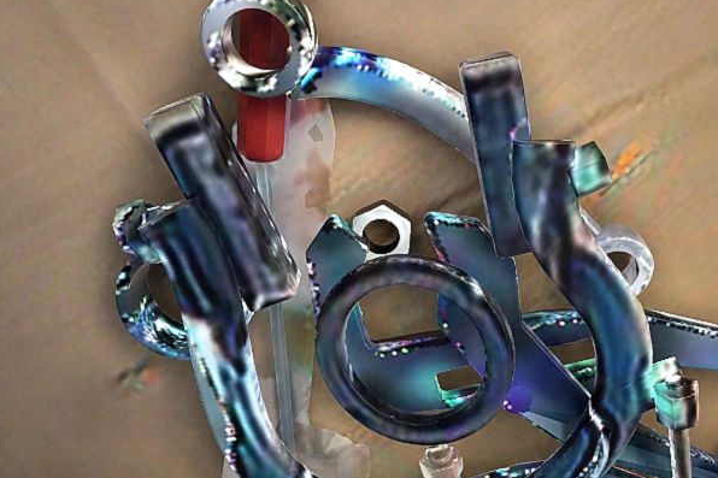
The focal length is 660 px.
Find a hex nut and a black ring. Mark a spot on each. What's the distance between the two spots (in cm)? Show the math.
Hex nut: at (399, 214), depth ≈ 15.9 cm
Black ring: at (377, 271), depth ≈ 14.4 cm
Offset across the image ≈ 1.3 cm
Depth offset = 15.9 - 14.4 = 1.5 cm
Distance = √(offset across the image² + depth offset²) = √(1.3² + 1.5²) = 2.0 cm
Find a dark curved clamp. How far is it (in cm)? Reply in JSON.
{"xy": [540, 216], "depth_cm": 13.8}
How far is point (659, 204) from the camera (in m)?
0.169
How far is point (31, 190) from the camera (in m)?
0.158
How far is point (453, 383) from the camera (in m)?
0.181
